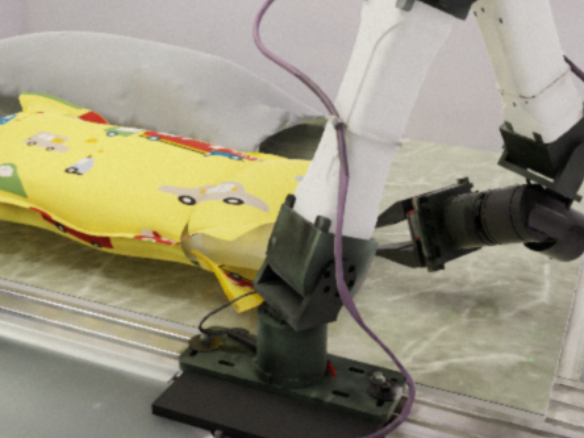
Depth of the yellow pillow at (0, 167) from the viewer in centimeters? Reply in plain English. 97.6 cm.
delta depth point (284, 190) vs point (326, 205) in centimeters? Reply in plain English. 23.9 cm farther.
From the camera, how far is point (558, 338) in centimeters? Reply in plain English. Estimated at 85.0 cm.
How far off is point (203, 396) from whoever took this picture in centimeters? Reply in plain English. About 72.4 cm.
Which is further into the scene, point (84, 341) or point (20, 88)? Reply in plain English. Probably point (20, 88).
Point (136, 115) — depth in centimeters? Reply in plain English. The depth is 123.7 cm.
